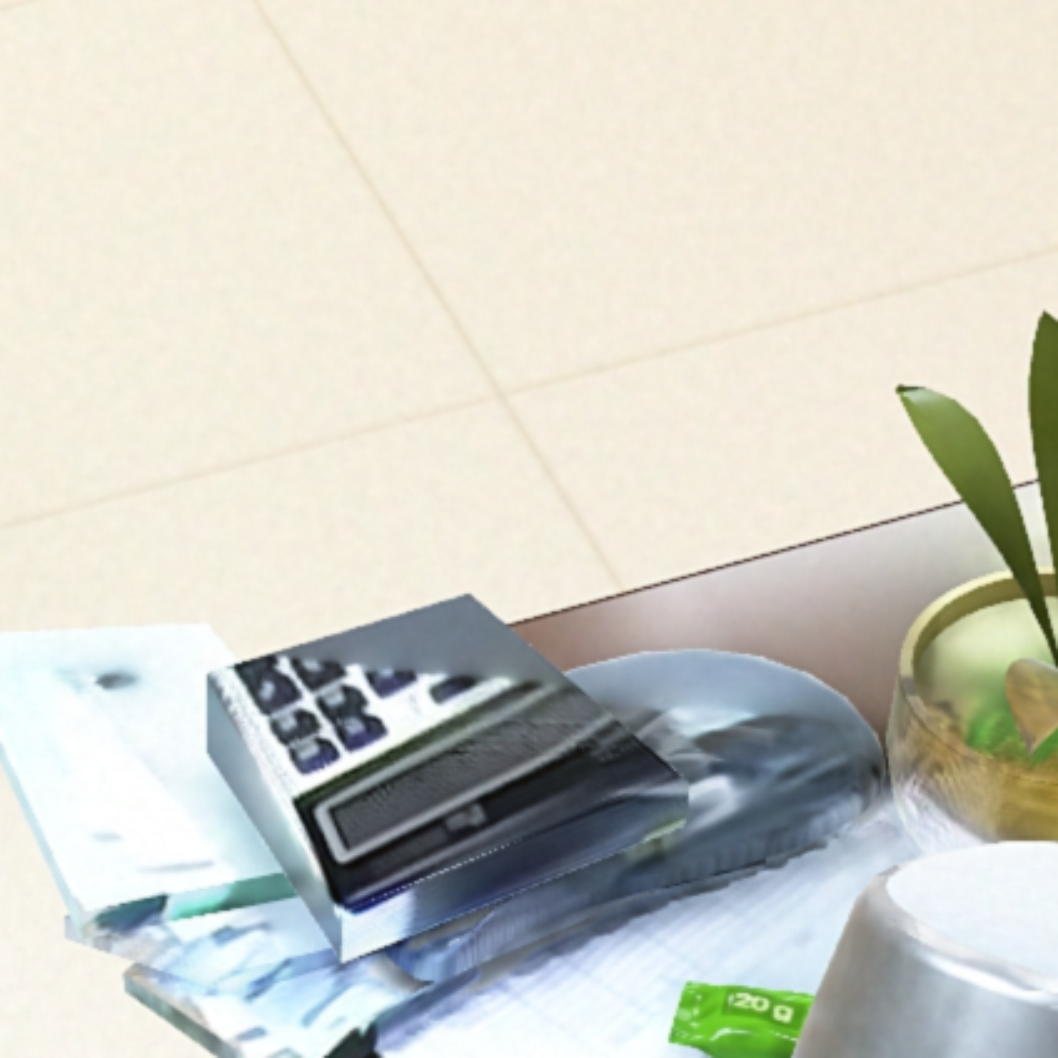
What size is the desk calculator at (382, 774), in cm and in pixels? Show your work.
Real size ≈ 12.3 cm
Endpoints: (254, 826), (586, 693)
Size in the image = √((586 - 254)² + (826 - 693)²) = 358 px
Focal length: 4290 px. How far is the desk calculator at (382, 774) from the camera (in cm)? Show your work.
Distance = focal length × real size / size in the image = 4290 × 12.3 / 358 = 147.4 cm
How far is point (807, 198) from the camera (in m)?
3.045
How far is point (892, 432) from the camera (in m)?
2.839
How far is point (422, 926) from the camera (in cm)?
140.0
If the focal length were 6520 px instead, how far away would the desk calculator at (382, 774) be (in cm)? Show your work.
Distance = focal length × real size / size in the image = 6520 × 12.3 / 358 = 224.0 cm
